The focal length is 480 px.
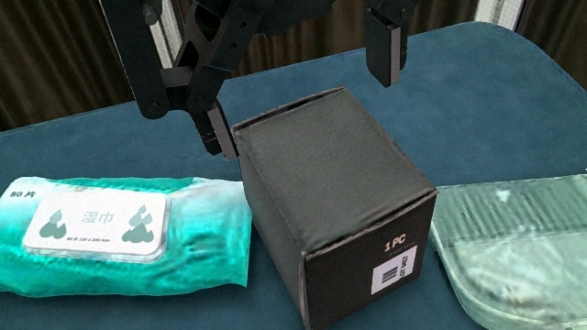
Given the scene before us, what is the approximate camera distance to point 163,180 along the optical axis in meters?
0.364

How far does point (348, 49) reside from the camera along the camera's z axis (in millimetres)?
821

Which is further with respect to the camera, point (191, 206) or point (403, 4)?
point (191, 206)

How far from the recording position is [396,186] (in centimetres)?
27.6

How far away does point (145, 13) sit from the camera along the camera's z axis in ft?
0.554

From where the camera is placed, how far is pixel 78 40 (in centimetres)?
78.5

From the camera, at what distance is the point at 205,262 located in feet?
1.066

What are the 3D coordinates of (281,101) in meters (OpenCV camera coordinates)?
(-0.012, -0.062, 0.474)

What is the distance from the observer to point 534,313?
1.041 ft

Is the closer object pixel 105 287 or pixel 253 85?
pixel 105 287

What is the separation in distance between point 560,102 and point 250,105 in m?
0.290

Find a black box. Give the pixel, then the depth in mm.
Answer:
[341, 189], 277 mm

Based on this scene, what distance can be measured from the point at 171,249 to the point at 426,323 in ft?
0.579

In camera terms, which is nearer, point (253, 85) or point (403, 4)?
point (403, 4)

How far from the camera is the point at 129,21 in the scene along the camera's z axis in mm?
167

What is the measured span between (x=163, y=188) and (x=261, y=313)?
0.115m

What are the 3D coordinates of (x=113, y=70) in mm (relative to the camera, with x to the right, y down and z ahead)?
(-315, -166, 845)

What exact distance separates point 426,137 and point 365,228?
194mm
